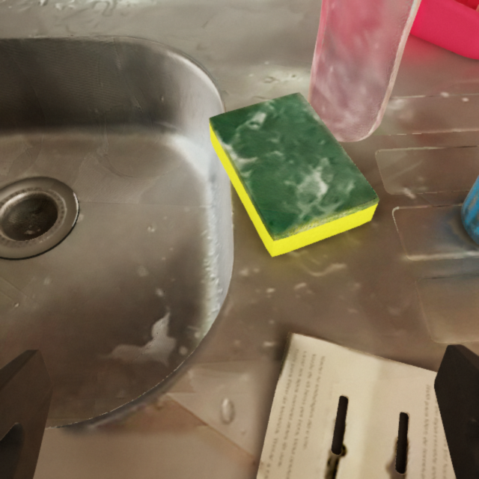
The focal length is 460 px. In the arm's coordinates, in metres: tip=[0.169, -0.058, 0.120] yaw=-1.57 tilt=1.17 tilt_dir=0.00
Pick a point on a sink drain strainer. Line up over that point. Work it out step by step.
Sink drain strainer: at (34, 226)
Spot straight below the gripper: (241, 459)
Gap right in the picture ≈ -0.202 m
Gap up in the picture ≈ 0.221 m
Picture right, in the arm's axes = (cos(yaw), sin(yaw)) = (cos(-1.57), sin(-1.57)) = (0.001, -1.000)
Picture up, in the arm's axes = (-sin(yaw), cos(yaw)) = (1.000, 0.001)
Move = gap right × picture right + gap up × picture up = -0.202 × (0.001, -1.000) + 0.221 × (1.000, 0.001) = (0.221, 0.202) m
Goal = tip + move = (0.169, -0.058) + (0.221, 0.202) = (0.390, 0.144) m
Distance to move = √(0.221² + 0.202²) = 0.299 m
Lined up already (within 0.02 m)? 0.299 ≥ 0.02, so no
